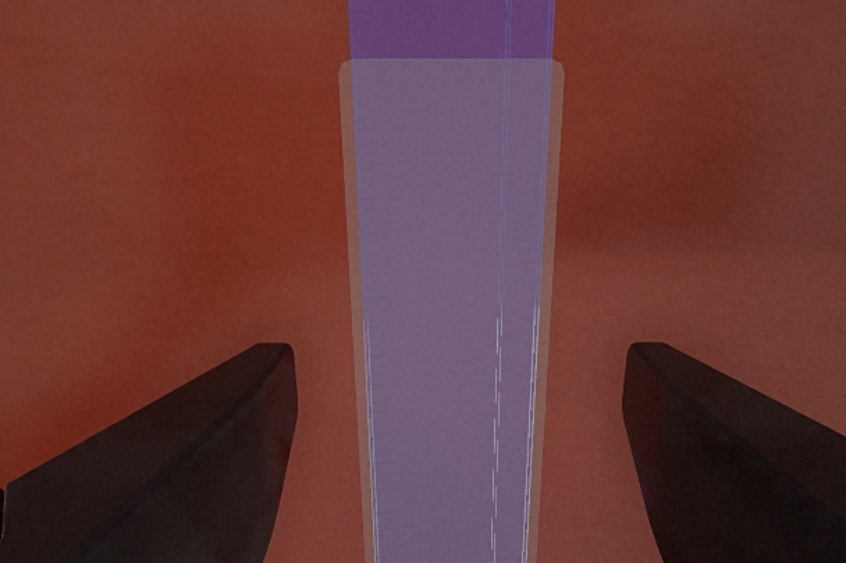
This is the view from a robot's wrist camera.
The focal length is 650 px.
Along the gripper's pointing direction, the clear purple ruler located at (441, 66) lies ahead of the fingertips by 23 millimeters.
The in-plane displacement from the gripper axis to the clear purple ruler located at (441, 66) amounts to 2 millimeters left and 37 millimeters up.
